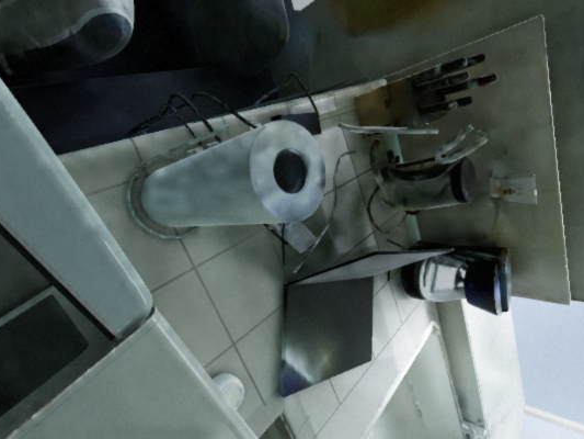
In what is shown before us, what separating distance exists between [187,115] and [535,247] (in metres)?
0.950

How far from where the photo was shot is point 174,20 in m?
0.893

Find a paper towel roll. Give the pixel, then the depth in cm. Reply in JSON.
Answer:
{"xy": [283, 187], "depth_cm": 31.8}

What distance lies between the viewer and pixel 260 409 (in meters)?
0.592

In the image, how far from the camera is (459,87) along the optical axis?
0.583 meters

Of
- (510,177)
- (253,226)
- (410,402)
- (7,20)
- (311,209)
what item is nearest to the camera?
(311,209)

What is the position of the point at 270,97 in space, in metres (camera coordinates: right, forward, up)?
(-0.068, 1.030, 0.392)

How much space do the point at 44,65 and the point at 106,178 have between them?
450mm

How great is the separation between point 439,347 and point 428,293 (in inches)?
13.97

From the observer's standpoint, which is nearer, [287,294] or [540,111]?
[287,294]

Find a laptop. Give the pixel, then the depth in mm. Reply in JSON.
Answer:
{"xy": [313, 323], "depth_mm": 665}

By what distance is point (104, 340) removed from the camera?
0.193m

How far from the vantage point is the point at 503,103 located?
706 mm

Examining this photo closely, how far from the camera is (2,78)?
752 mm

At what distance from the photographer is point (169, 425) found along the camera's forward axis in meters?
0.185

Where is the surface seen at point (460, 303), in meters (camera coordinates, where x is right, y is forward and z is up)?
(0.538, 0.988, -0.266)

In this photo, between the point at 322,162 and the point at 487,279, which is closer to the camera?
the point at 322,162

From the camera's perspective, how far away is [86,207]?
0.541 feet

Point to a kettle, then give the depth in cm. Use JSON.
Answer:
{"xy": [441, 188], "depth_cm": 72.8}

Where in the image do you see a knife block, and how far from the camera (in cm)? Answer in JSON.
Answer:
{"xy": [410, 92], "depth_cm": 65.3}

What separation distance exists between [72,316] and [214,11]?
31.24 inches
